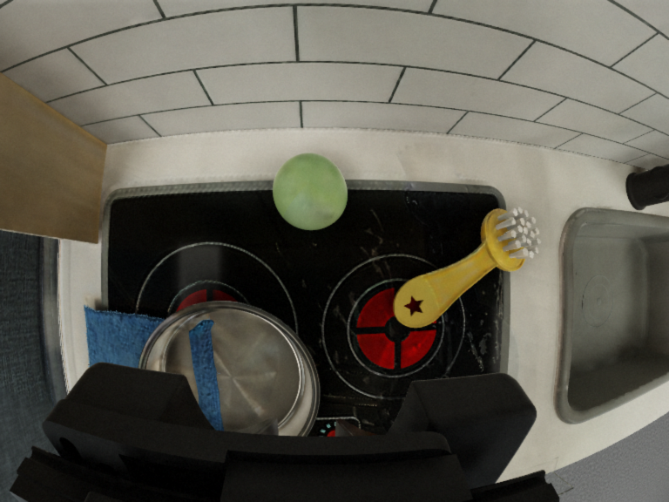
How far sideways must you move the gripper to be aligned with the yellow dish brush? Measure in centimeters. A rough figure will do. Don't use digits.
right by nine centimetres
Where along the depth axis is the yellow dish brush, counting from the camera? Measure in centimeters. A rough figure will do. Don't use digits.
nineteen centimetres
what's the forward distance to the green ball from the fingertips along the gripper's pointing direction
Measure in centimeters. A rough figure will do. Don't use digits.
five centimetres
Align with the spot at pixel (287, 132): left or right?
left
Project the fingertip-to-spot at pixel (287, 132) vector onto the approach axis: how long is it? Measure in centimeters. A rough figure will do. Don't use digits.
eleven centimetres
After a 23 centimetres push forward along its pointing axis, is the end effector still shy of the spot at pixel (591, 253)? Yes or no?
no
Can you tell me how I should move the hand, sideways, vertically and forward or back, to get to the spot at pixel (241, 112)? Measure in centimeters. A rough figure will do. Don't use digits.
left by four centimetres, then up by fourteen centimetres, then forward by nine centimetres
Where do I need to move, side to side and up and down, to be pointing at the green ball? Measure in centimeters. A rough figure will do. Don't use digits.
right by one centimetre, then up by ten centimetres
